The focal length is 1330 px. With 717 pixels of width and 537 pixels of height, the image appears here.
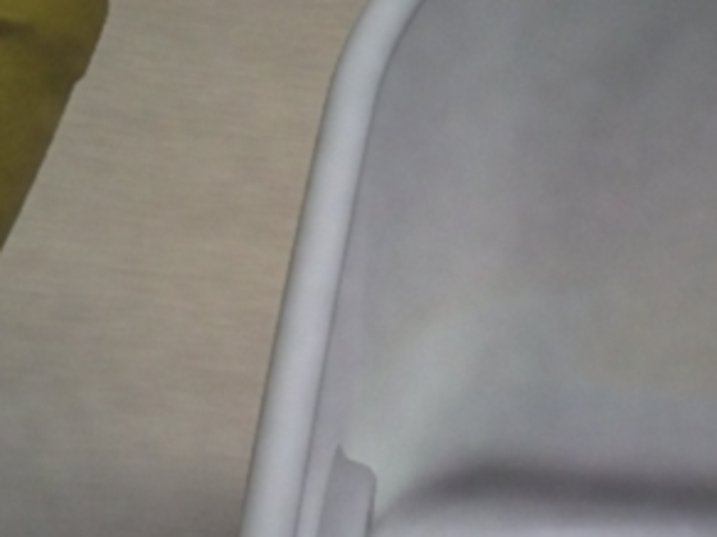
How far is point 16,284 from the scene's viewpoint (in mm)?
247

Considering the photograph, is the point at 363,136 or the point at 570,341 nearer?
the point at 363,136

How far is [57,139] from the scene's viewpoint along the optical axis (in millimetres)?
261

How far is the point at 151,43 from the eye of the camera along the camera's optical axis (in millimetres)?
272

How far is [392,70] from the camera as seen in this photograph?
0.106 metres

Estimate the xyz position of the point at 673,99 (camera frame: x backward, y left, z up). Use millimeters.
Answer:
(-145, -35, 18)

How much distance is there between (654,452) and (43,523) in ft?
0.344

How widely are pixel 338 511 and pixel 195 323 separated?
0.133 m

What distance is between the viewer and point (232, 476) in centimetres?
23.5

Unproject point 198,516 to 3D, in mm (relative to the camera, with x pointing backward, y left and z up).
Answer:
(-231, 28, -43)

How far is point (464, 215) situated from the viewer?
0.151 meters

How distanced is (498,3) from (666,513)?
0.455 ft

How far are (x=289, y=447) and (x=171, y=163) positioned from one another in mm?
181

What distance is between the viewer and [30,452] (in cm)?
23.4

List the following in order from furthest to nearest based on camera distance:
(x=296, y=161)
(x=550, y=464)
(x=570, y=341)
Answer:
(x=296, y=161) > (x=550, y=464) > (x=570, y=341)

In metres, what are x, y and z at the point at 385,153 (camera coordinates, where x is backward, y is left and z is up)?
(-0.116, -0.002, 0.010)

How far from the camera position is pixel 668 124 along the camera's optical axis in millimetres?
149

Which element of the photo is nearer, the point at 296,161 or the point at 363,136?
the point at 363,136

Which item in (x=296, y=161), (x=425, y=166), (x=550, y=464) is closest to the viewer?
(x=425, y=166)

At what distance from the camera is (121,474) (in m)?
0.234

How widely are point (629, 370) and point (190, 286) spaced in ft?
0.291

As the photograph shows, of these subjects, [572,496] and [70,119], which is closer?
[572,496]
